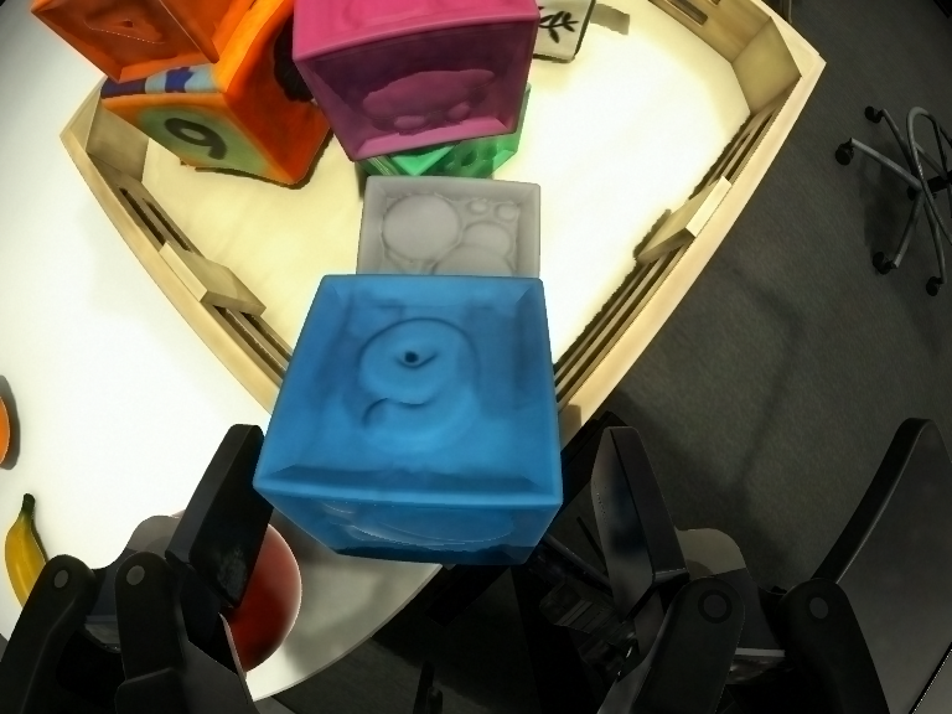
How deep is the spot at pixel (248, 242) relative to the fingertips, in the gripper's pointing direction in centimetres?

Roughly 10.0 cm.

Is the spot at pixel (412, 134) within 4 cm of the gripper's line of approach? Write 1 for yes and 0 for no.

0

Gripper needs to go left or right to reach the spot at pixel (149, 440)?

Left.

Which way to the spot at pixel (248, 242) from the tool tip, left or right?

Left.

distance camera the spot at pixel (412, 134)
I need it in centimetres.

Roughly 11.6 cm.

